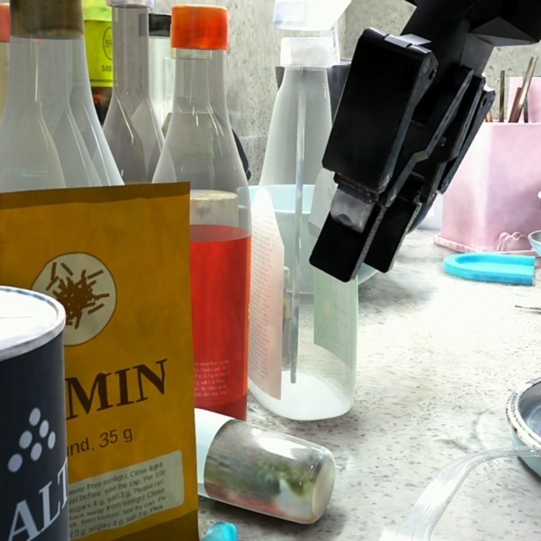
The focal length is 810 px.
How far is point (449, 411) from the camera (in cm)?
54.0
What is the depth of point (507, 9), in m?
0.323
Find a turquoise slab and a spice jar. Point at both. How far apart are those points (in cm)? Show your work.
Turquoise slab: at (488, 271), depth ~ 91.0 cm
Spice jar: at (306, 478), depth ~ 38.1 cm
Offset in the image plane ~ 24.6 cm
Depth offset = 91.0 - 38.1 = 52.9 cm
Distance = sqrt(offset in the image plane**2 + depth offset**2) = sqrt(24.6**2 + 52.9**2) = 58.3 cm
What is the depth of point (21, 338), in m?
0.222
